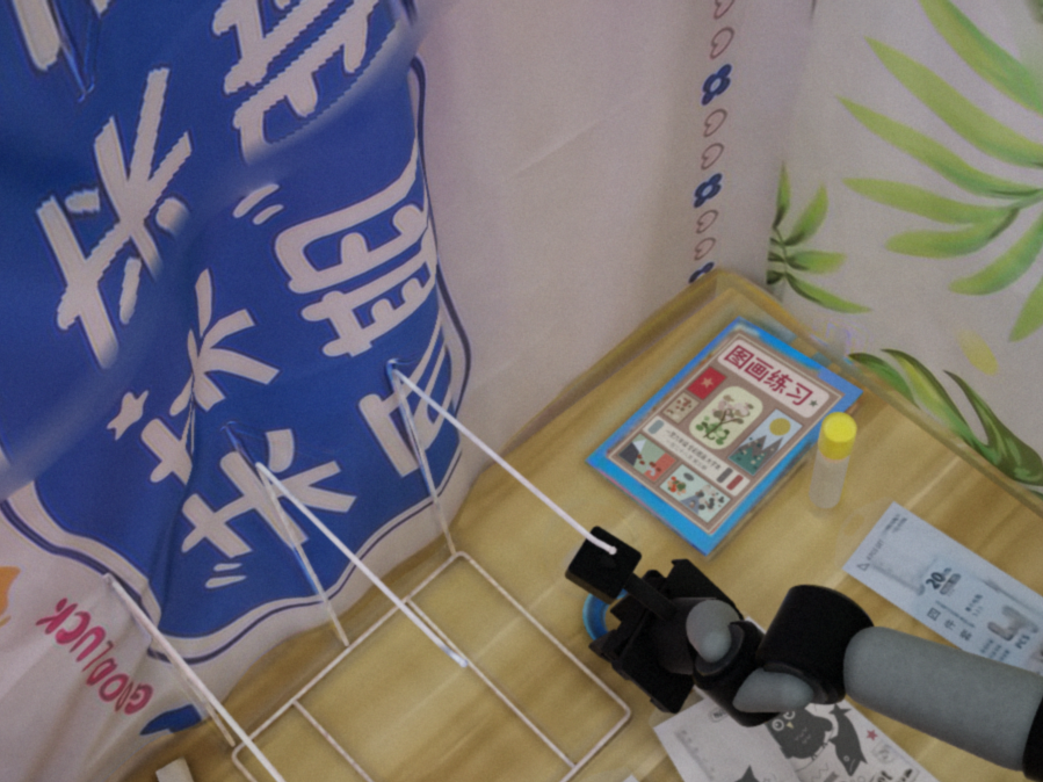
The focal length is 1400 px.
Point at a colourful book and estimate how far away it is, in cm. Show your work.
Pixel: (710, 479)
Edges: (673, 378), (779, 481)
Span in the image = √((779 - 673)² + (481 - 378)²) = 148 px
Physical span ≈ 13.8 cm
Distance = focal length · physical span / span in the image = 1400 · 13.8 / 148 = 130.5 cm
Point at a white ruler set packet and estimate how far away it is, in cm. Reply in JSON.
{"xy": [864, 770], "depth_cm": 109.3}
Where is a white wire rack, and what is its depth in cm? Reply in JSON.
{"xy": [152, 630], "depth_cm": 86.9}
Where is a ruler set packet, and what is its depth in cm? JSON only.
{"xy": [931, 581], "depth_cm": 117.0}
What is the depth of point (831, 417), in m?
1.112
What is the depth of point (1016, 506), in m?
1.207
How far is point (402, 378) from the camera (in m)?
0.957
